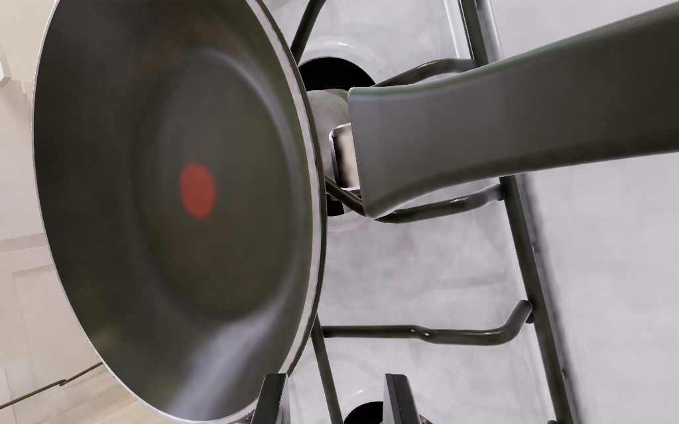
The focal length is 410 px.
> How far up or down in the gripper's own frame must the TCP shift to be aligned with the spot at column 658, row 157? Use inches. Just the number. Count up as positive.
2.5
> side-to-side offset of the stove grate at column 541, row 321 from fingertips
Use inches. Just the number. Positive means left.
-3.6
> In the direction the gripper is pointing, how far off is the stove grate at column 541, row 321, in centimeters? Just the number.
6.6
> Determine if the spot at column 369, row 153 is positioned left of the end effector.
no
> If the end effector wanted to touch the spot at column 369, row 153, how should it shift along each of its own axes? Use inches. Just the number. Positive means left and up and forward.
(-0.4, 2.6, 1.5)
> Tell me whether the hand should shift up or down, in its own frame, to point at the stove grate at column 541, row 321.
down
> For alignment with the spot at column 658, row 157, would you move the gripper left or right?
right
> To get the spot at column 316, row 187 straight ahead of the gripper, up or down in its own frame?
up
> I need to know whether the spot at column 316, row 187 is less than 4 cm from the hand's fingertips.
no
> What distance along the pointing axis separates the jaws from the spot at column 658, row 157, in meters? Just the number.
0.052
